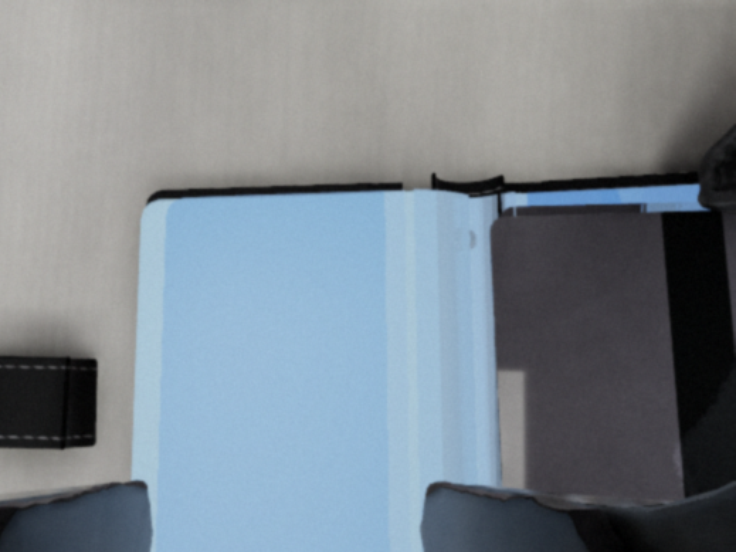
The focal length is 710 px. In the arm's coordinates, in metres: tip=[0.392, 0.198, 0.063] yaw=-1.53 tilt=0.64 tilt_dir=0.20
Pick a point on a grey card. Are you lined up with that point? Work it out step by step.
Grey card: pixel (609, 207)
Where the gripper would land if it went straight down: (302, 452)
Gap right in the picture ≈ 0.069 m
Gap up in the picture ≈ 0.054 m
Picture right, in the arm's axes = (cos(yaw), sin(yaw)) = (cos(-1.53), sin(-1.53)) = (0.041, -0.999)
Picture up, in the arm's axes = (-sin(yaw), cos(yaw)) = (0.999, 0.041)
Move = gap right × picture right + gap up × picture up = 0.069 × (0.041, -0.999) + 0.054 × (0.999, 0.041) = (0.057, -0.067) m
New position = tip + move = (0.392, 0.198) + (0.057, -0.067) = (0.449, 0.131) m
Length of the move = √(0.057² + (-0.067)²) = 0.088 m
Lined up (within 0.02 m)? 0.088 ≥ 0.02, so no
